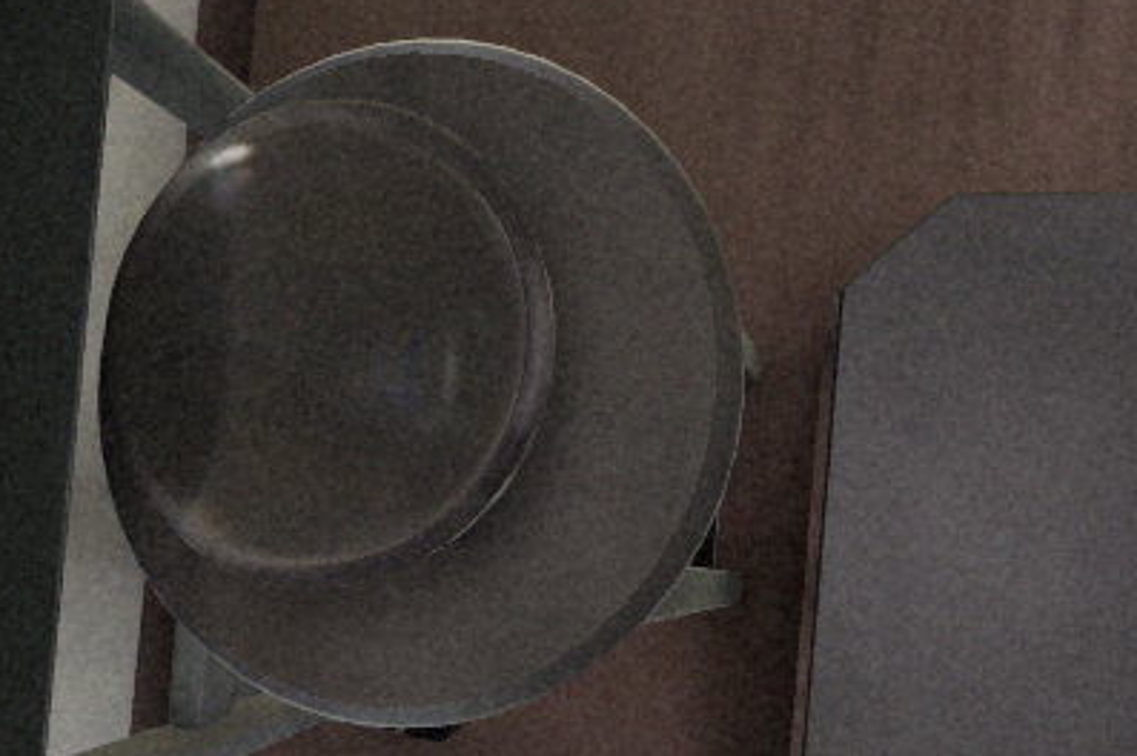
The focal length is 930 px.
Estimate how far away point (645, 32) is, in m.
0.893
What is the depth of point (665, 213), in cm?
30.4
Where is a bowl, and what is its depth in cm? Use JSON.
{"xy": [385, 399], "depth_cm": 32.0}
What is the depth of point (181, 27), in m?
0.906
